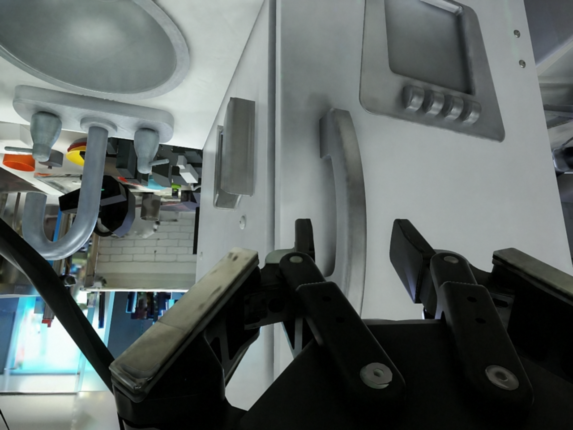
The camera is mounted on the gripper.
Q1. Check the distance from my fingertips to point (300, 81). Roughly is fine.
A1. Estimated at 11 cm.

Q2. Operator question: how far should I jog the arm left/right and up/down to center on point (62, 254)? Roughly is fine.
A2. Move the gripper 26 cm to the left and 10 cm down.

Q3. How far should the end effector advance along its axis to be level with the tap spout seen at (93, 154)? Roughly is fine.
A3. It's 22 cm.

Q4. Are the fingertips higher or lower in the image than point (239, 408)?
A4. In the image, the fingertips appear higher than point (239, 408).

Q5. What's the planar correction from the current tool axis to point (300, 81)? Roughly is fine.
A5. Aligning the claw with point (300, 81) in the tool frame takes 2 cm to the left and 7 cm up.

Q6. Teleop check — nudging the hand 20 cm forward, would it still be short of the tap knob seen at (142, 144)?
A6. Yes.

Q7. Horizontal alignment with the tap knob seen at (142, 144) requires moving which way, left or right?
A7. Left, as far as I can tell.

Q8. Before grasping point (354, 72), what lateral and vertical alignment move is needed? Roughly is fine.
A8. 2 cm to the right and 7 cm up, roughly.

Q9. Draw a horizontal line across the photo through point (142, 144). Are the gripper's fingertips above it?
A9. No.

